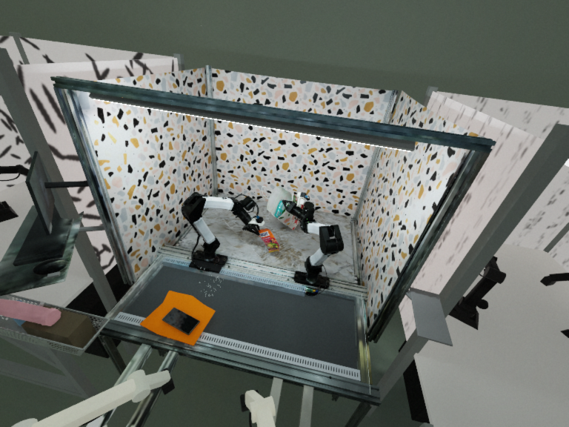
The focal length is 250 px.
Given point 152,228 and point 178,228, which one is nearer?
point 152,228

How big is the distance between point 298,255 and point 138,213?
3.072 ft

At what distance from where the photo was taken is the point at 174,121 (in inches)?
57.47

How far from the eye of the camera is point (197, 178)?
184.0 centimetres

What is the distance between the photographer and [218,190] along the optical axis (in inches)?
85.35

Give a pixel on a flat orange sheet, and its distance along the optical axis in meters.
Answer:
[183,304], 1.228 meters

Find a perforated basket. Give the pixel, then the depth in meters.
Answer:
[6, 329], 0.951 meters

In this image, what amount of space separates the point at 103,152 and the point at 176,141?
1.778 feet

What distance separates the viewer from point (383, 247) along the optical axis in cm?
132.8

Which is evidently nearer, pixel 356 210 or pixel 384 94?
pixel 384 94

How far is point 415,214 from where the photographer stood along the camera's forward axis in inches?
40.92

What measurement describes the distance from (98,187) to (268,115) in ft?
2.474

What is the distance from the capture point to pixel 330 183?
77.05 inches

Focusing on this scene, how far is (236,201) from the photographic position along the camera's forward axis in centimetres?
138.4

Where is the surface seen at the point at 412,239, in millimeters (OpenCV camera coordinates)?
(515, 106, 1010)

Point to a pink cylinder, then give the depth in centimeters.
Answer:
(35, 310), 95.4 centimeters

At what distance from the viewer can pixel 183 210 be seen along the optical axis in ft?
3.897

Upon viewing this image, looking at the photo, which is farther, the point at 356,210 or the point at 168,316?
the point at 356,210

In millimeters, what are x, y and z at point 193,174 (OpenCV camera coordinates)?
(-644, -276, 1780)

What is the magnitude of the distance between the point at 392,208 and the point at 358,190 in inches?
24.68
